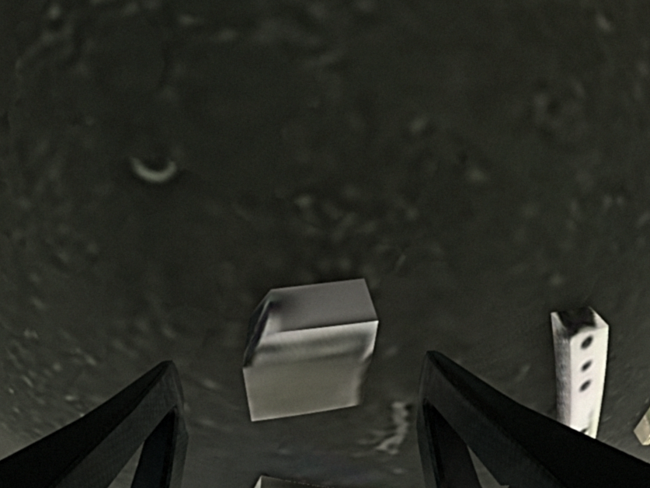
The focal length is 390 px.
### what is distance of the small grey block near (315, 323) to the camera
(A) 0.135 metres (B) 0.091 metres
(B) 0.091 metres

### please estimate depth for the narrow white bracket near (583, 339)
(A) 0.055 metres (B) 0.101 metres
(B) 0.101 metres

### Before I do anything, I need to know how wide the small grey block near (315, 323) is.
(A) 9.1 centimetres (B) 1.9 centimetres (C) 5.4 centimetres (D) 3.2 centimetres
(D) 3.2 centimetres

